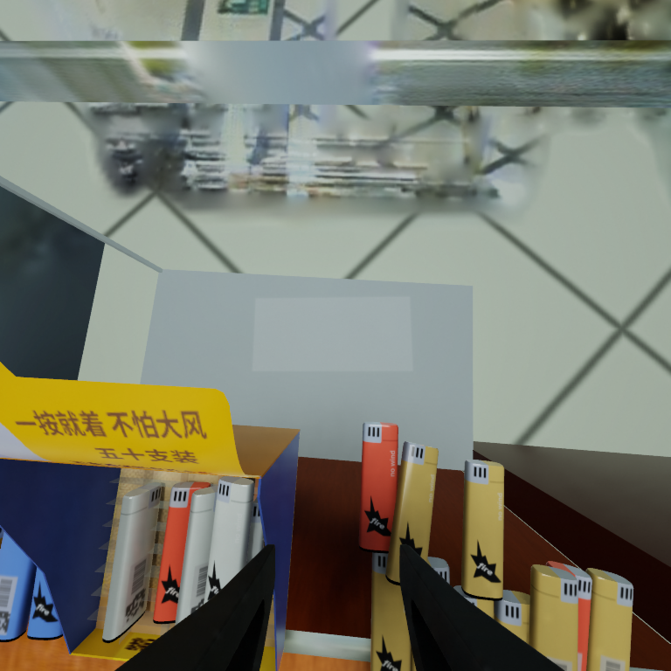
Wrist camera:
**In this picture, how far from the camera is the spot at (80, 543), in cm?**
Around 16.9 centimetres

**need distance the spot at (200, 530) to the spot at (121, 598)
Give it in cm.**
Around 5.8 centimetres

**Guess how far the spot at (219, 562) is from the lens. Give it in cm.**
Around 16.6 centimetres

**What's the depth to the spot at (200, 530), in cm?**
Around 17.1 centimetres

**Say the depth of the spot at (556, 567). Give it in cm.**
Around 17.3 centimetres

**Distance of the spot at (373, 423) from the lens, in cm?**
Around 19.1 centimetres

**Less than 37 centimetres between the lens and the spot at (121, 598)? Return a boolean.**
True

